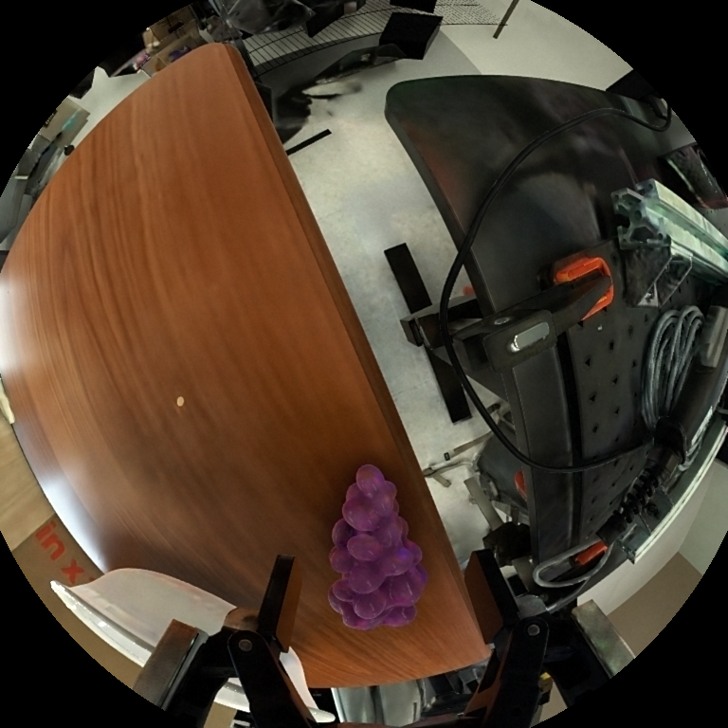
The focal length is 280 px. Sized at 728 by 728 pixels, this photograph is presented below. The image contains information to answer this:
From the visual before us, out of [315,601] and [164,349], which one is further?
[315,601]

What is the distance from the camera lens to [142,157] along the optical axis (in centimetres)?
7.2

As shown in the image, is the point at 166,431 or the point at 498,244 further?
the point at 498,244

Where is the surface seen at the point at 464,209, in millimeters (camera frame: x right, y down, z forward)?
(52, -81, 122)

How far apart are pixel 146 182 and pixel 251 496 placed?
0.15 meters

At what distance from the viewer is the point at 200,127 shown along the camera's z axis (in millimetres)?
72

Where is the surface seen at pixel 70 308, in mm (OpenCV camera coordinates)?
(-157, -30, 85)

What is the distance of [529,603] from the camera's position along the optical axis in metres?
0.06

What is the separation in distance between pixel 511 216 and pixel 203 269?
153 mm

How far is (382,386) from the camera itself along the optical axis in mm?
100

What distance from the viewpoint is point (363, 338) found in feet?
0.32

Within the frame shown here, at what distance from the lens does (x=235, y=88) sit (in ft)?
0.22

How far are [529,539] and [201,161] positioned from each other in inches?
15.51

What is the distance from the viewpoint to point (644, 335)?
0.12m

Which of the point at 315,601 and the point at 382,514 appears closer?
the point at 382,514

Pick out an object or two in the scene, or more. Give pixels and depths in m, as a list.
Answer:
- grey cable (543, 566): 0.143 m
- purple grapes (393, 567): 0.073 m
- black cylindrical handle (668, 426): 0.099 m

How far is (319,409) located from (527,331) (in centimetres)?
8.1

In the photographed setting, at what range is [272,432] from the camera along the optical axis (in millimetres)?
98
